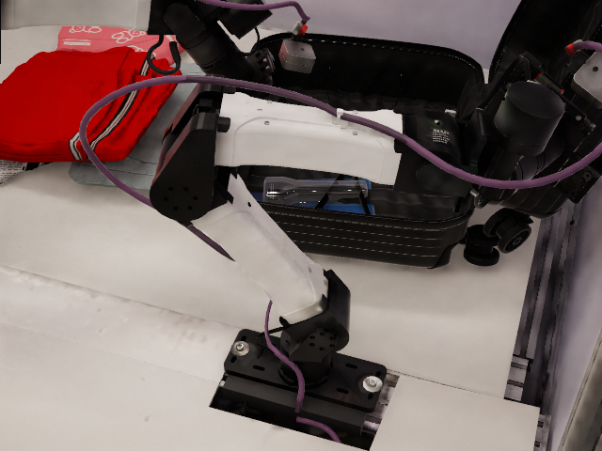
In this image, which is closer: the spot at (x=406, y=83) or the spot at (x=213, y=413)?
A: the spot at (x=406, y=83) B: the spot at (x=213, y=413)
B
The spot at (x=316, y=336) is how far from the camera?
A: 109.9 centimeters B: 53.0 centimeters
A
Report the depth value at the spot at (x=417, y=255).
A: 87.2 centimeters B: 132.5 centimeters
B
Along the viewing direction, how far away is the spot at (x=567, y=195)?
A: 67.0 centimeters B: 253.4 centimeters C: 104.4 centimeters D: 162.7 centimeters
C
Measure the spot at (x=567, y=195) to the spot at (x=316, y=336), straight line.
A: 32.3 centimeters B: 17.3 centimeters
A
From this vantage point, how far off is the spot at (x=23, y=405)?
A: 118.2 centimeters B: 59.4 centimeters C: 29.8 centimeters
A
